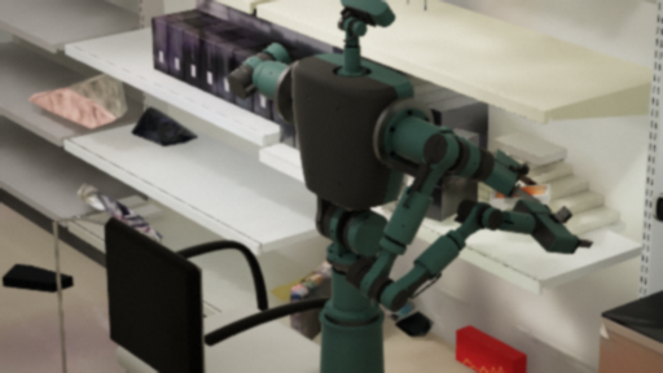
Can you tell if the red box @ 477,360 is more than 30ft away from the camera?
No
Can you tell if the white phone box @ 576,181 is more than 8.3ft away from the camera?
Yes
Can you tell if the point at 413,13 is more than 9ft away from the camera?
Yes
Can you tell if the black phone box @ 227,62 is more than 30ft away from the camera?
No
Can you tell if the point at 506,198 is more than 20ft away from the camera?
No
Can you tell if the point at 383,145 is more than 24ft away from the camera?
No
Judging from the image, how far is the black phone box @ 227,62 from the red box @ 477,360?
4ft
